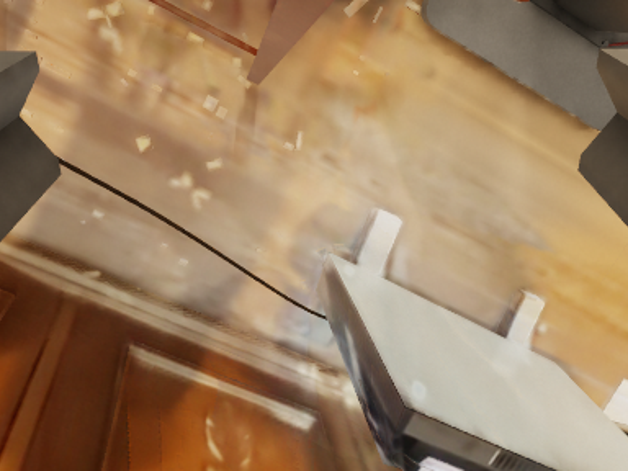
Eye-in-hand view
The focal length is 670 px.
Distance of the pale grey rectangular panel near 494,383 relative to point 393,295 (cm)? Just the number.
23.6

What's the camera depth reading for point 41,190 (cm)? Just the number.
10.0

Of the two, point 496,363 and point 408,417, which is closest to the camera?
point 408,417

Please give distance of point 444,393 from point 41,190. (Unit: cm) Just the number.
76.8

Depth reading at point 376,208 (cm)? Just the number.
119.6

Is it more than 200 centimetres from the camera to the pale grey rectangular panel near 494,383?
no

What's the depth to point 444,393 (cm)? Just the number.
81.4

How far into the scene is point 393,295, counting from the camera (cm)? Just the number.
112.8

